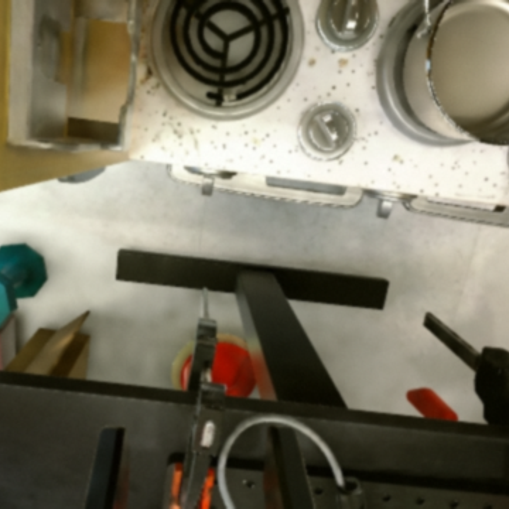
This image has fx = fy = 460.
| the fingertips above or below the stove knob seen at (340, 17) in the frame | below |
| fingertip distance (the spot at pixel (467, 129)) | 401 mm |
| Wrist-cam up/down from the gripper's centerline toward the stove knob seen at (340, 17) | up |
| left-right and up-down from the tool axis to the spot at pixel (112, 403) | left by 58 mm and down by 159 mm |
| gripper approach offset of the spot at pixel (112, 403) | 160 mm |
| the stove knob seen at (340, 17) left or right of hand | right |
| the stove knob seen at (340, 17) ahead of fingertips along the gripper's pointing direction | 357 mm |
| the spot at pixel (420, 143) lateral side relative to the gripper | right |
